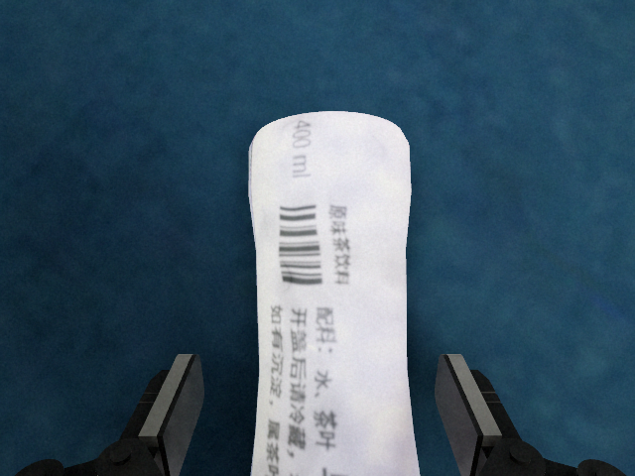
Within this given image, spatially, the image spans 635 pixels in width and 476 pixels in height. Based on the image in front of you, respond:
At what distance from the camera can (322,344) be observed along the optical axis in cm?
13.2

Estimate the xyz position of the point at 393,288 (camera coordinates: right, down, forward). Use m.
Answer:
(0.026, 0.017, 0.142)

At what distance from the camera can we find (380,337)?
0.136m

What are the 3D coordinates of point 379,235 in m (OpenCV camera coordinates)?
(0.021, -0.001, 0.139)

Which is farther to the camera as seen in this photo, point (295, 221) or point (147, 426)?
point (295, 221)

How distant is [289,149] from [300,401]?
82 mm

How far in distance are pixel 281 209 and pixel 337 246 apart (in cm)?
2.3

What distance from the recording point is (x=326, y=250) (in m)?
0.134

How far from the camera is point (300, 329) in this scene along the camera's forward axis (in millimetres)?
134

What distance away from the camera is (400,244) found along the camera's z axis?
0.148 meters

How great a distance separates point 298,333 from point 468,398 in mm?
55

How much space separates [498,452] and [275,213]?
9.5 cm

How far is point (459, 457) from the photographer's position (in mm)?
127

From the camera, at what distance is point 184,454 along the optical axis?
13.0cm

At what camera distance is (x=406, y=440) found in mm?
138

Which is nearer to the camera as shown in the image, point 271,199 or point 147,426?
point 147,426
